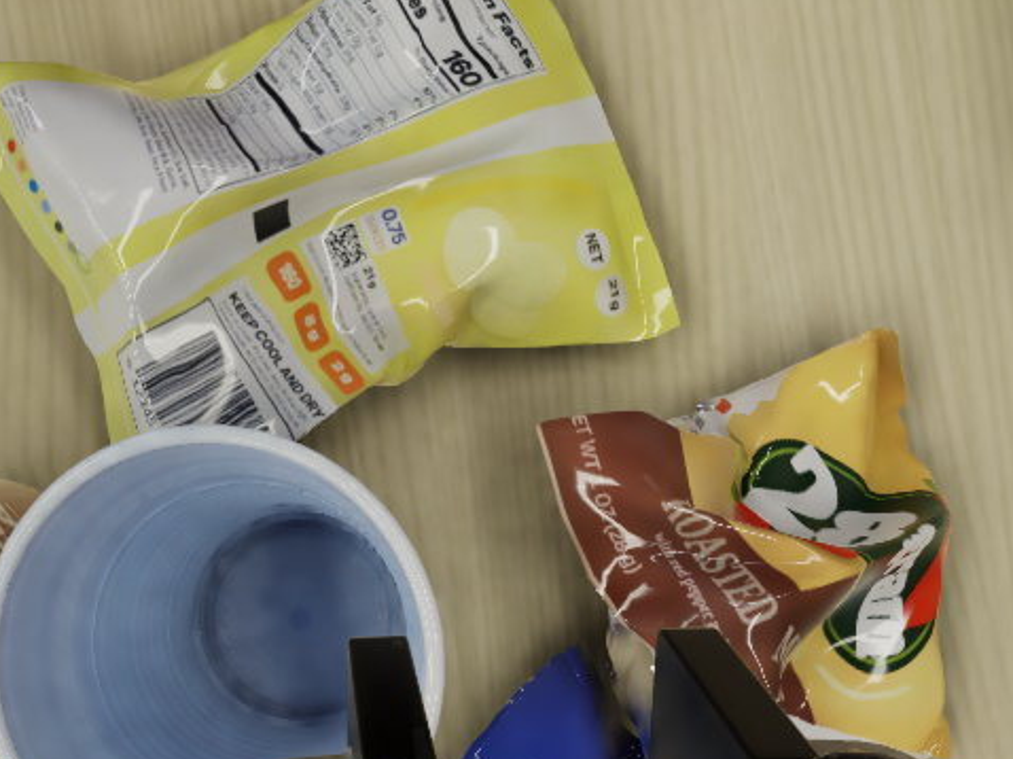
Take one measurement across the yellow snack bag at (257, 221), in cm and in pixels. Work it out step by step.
Real size: about 14.3 cm
Endpoints: (69, 303), (588, 78)
Size in pixels = sqrt((588 - 69)^2 + (303 - 78)^2) = 566 px
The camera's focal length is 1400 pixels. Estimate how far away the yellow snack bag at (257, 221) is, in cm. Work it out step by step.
Depth = focal length * real size / size in pixels = 1400 * 14.3 / 566 = 35.4 cm
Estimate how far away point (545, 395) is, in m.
0.375
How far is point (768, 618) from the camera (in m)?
0.306
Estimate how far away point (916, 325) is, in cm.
36.3
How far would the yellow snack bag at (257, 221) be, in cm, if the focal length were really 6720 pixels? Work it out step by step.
Depth = focal length * real size / size in pixels = 6720 * 14.3 / 566 = 169.8 cm
